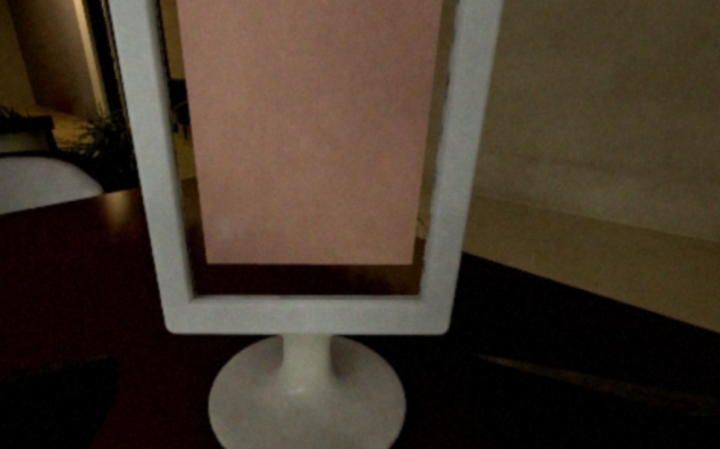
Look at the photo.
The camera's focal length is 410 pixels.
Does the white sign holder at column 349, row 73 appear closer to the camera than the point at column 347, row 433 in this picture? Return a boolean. true
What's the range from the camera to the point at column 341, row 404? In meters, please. Maybe 0.169 m.
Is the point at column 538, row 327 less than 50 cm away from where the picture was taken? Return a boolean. true
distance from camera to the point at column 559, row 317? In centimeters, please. The point at column 559, row 317 sits about 26.1 cm away.
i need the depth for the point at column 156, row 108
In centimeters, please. Estimated at 12.9 cm.
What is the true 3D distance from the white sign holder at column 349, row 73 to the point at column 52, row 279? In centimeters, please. That's roughly 26.3 cm.
